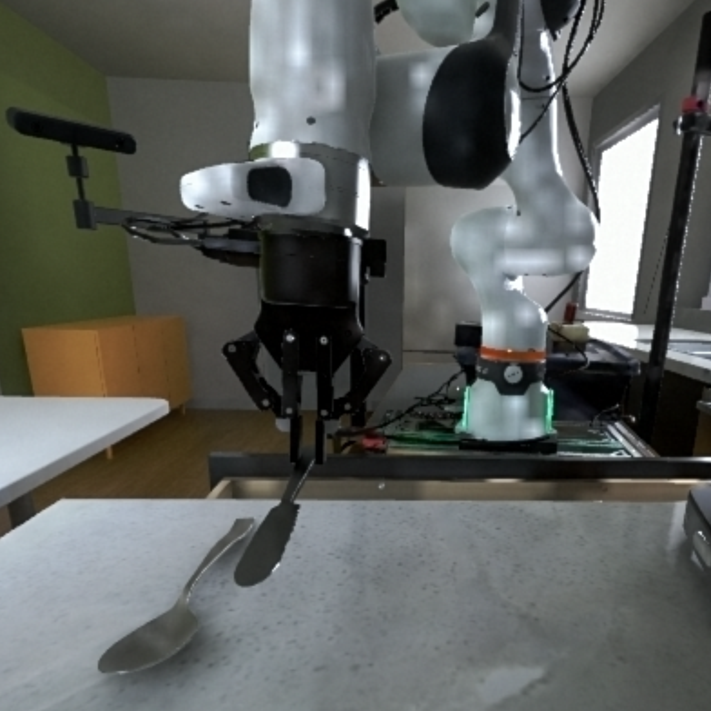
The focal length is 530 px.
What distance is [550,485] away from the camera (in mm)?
701

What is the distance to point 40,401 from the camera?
1747mm

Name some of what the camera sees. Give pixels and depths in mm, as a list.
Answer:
- knife (258, 548): 287 mm
- steel spoon (158, 633): 290 mm

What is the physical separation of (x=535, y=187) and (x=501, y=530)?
0.57 m

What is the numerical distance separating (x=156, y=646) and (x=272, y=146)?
1.042ft

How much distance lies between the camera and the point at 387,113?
0.44m

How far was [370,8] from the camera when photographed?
40.1cm

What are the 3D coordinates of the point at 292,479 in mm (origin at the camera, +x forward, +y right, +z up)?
(385, -44, -94)

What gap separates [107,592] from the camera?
0.34 meters

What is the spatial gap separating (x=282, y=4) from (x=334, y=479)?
527mm

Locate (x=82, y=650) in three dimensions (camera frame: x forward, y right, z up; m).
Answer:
(0.284, -0.147, -0.163)

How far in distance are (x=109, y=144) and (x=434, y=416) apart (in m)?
0.71

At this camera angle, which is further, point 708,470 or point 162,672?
point 708,470

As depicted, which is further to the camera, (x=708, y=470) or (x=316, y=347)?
(x=708, y=470)

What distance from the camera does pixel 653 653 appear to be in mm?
251

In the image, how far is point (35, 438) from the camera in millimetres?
1336

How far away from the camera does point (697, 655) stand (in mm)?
247

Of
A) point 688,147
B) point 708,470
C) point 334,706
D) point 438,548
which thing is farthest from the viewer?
point 688,147
